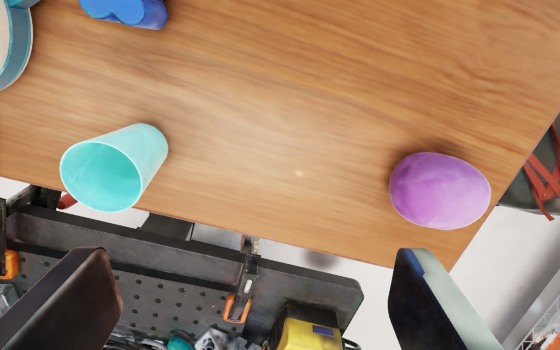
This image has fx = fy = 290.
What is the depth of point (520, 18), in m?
0.20
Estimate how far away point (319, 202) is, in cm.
26.2
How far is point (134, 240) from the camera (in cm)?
33.0
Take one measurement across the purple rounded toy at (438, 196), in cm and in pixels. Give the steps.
Actual size ~ 5.7 cm
Edge pixels: (433, 227), (446, 155)
Size in the image = sqrt((446 - 433)**2 + (227 - 155)**2) = 73 px
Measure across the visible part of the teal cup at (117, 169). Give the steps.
Actual size ~ 4.8 cm
Edge pixels: (105, 134), (130, 207)
Size in the image = sqrt((130 - 105)**2 + (207 - 134)**2) = 77 px
